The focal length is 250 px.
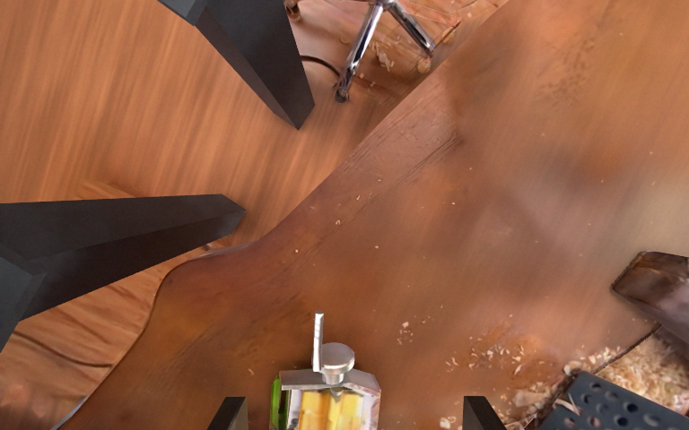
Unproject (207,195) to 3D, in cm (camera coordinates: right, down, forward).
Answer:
(-46.7, -6.6, 84.5)

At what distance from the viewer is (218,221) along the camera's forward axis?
2.519 ft

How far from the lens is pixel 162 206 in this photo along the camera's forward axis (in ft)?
1.951

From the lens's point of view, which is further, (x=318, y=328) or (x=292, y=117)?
(x=292, y=117)

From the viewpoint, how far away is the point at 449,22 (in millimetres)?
833

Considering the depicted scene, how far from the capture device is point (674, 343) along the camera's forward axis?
0.267m

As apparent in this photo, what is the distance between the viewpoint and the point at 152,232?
48.6cm

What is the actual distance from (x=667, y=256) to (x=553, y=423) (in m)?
0.199

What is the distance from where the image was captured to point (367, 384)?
0.222 meters

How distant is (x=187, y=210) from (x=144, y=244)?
18.9 cm

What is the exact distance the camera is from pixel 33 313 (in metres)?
0.346

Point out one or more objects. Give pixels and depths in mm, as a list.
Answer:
- office chair (377, 13): 775 mm

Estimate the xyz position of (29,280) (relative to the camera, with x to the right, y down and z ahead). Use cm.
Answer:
(-30.1, 6.3, 23.6)

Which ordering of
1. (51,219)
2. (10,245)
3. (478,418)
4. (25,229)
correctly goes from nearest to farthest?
(478,418), (10,245), (25,229), (51,219)

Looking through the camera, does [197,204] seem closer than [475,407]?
No

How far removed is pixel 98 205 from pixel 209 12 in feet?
1.300

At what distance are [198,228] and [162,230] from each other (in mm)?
156

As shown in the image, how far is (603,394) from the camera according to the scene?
23.5 cm
